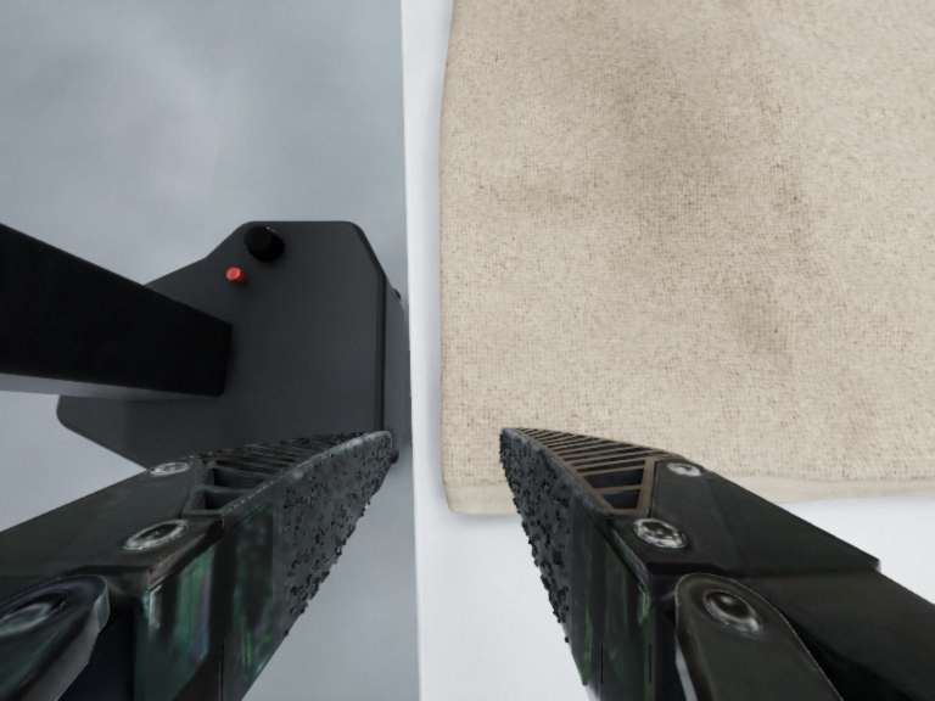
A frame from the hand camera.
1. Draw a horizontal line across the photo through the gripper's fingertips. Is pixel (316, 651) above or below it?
In the photo, pixel (316, 651) is below the gripper's fingertips.
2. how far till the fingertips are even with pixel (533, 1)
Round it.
Pixel (533, 1) is 10 centimeters ahead.
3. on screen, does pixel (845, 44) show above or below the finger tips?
In the photo, pixel (845, 44) is above the finger tips.
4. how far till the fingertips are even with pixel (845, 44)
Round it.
Pixel (845, 44) is 8 centimeters ahead.
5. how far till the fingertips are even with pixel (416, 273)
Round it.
Pixel (416, 273) is 6 centimeters ahead.
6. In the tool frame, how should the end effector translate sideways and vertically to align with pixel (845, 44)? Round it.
Go 22 centimeters to the right and 20 centimeters up.
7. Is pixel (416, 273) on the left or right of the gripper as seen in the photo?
My answer: left.
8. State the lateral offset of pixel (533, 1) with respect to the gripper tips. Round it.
Approximately 5 centimeters to the right.
